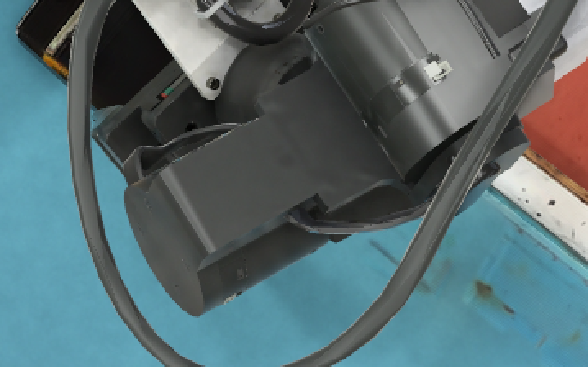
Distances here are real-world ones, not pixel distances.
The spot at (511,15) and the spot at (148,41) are 30.7 cm apart.
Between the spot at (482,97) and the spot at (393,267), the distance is 27.0 cm.
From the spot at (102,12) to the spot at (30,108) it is 20.1 cm.
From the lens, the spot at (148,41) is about 90.7 cm away.
